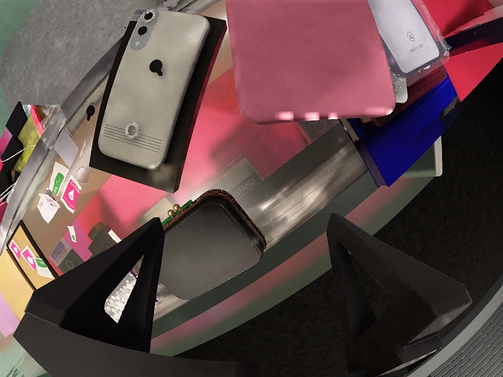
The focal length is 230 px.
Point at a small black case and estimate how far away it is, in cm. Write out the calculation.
Position in the image: (228, 241)
Edge pixels: (183, 208), (224, 282)
Size in the image = sqrt((224 - 183)^2 + (282 - 208)^2) = 85 px
Physical size: about 7.8 cm
Depth = focal length * physical size / size in the image = 230 * 7.8 / 85 = 21.1 cm
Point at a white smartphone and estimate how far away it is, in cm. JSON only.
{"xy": [162, 40], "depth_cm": 16.5}
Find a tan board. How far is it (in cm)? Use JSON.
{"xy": [33, 277], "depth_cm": 24.2}
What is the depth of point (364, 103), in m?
0.10
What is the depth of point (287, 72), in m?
0.10
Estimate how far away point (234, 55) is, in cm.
9.4
